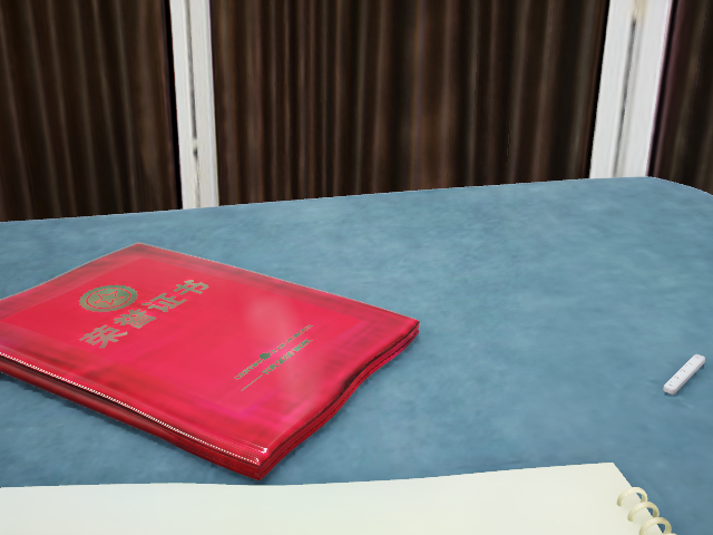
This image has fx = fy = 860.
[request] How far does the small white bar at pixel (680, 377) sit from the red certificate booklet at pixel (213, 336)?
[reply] ~24.5 centimeters
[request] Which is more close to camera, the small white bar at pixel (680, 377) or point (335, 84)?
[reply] the small white bar at pixel (680, 377)
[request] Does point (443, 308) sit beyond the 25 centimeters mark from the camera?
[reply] yes
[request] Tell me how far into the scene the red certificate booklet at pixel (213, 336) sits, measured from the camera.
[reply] ~46.1 centimeters
